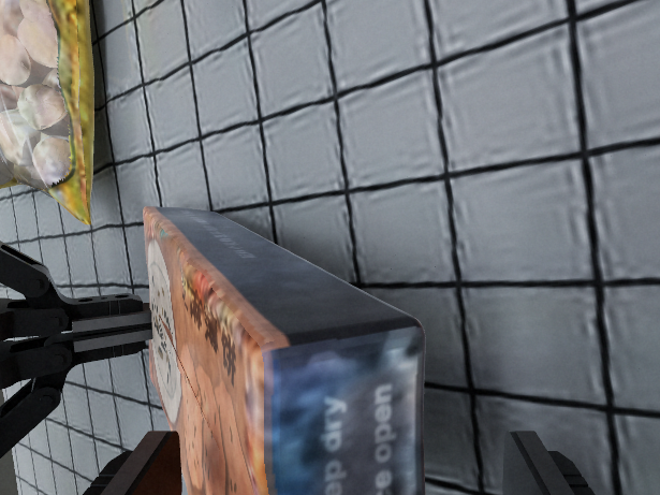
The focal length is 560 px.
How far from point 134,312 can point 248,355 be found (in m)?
0.177

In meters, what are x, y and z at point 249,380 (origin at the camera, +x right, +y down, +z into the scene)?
(-0.016, 0.027, 0.116)

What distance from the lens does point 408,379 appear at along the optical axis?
123 millimetres

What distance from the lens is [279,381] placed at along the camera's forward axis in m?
0.111

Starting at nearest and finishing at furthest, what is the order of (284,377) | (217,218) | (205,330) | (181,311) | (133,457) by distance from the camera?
(284,377) → (133,457) → (205,330) → (181,311) → (217,218)

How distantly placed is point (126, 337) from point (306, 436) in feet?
0.599

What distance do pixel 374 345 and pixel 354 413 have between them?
1.5 cm

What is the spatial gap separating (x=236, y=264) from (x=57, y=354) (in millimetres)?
134

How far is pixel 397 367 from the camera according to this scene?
4.79 inches

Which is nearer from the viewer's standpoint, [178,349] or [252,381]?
[252,381]

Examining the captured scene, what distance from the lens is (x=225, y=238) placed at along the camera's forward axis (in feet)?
0.694

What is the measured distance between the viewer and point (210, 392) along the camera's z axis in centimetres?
16.0

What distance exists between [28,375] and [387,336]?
20.3cm

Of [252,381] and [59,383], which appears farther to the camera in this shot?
[59,383]

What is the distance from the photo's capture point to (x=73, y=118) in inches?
13.04

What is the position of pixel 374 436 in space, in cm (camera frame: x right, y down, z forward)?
(1.0, 4.1, 12.2)

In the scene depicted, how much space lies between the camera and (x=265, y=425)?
4.44 inches

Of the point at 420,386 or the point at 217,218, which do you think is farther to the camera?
the point at 217,218

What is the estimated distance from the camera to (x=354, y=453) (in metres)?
0.121

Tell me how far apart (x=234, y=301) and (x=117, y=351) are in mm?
162

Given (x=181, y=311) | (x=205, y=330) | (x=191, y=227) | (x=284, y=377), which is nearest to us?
(x=284, y=377)

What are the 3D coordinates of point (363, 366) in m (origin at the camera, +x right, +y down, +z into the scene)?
(0.007, 0.025, 0.118)

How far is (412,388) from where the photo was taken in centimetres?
12.4
